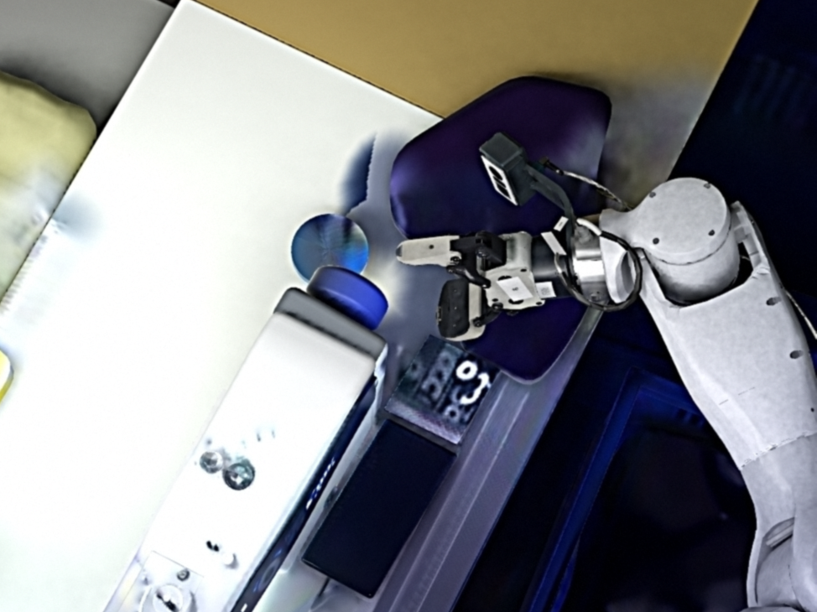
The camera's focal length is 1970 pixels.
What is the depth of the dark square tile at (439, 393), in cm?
199.2
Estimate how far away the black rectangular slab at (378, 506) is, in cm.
191.1
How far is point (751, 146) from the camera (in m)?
2.428
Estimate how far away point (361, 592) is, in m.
1.842
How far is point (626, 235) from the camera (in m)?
1.658
